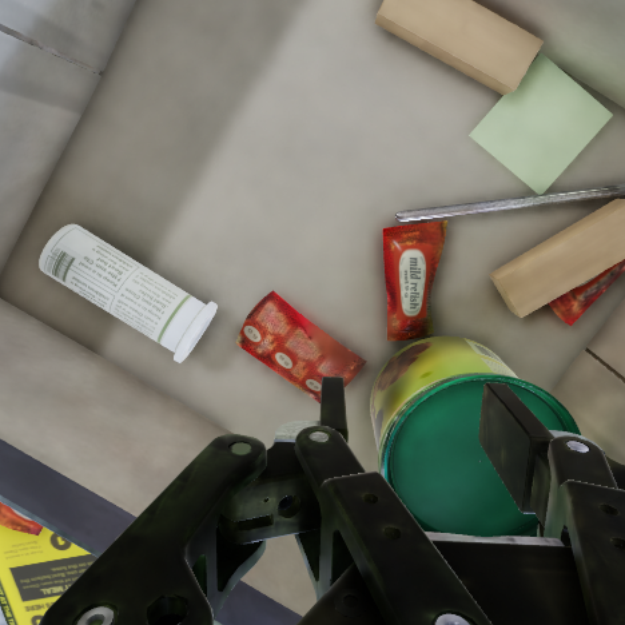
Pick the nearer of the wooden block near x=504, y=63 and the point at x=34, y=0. point at x=34, y=0
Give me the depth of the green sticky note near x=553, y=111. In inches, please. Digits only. 9.6
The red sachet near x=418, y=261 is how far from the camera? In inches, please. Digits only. 10.1
